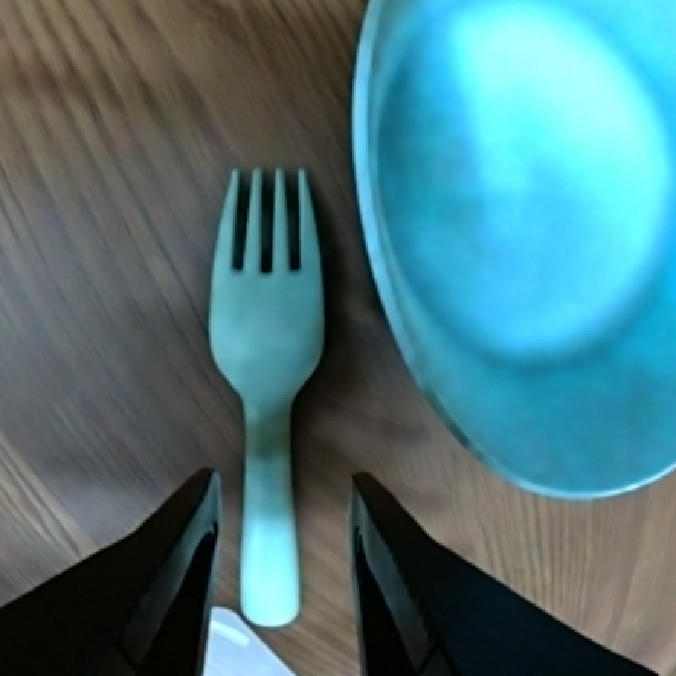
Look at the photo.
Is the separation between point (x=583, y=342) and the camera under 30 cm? Yep
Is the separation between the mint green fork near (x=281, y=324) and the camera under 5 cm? Nope
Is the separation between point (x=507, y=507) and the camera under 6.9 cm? Nope
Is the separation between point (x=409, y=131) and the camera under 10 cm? Yep
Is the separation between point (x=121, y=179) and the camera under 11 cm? Yep
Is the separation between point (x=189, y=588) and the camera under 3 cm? Nope
